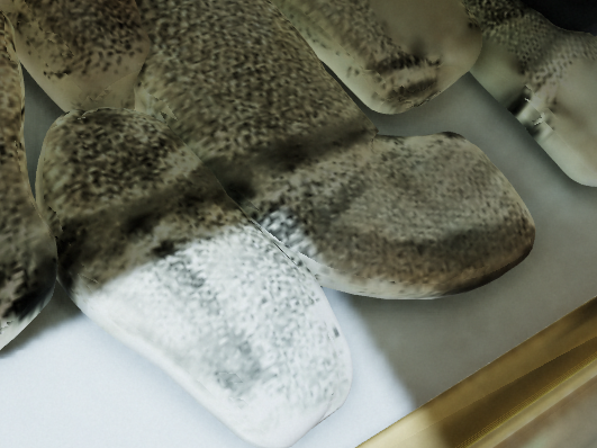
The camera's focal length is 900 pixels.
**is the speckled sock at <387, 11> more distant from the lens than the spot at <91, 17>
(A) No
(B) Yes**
B

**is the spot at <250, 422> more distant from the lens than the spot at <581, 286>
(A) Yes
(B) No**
B

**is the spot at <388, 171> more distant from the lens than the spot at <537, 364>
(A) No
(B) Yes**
B

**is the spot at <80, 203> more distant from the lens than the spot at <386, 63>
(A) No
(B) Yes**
A

